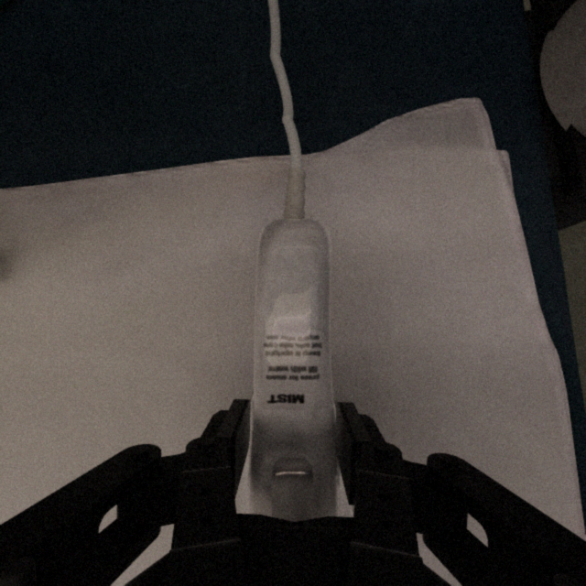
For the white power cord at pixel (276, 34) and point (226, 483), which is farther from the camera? the white power cord at pixel (276, 34)
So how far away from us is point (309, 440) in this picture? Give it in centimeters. approx. 12.3 cm
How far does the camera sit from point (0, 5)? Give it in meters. approx. 0.270 m
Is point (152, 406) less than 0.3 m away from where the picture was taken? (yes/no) yes
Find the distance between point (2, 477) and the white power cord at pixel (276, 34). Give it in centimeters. approx. 33.3 cm
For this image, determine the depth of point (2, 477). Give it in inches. approx. 9.1 in
